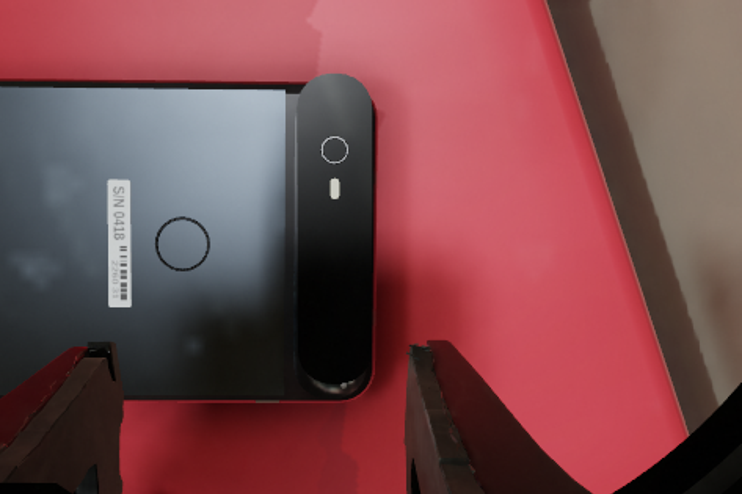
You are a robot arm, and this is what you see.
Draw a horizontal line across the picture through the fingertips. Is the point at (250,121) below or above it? Above.
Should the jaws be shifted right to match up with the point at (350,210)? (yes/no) Yes.
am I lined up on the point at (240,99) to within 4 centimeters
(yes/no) Yes.
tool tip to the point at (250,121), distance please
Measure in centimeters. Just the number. 11.8
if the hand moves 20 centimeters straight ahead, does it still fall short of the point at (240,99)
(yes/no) No.
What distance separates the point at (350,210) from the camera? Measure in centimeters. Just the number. 21.6
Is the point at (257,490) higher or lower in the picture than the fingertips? Lower.
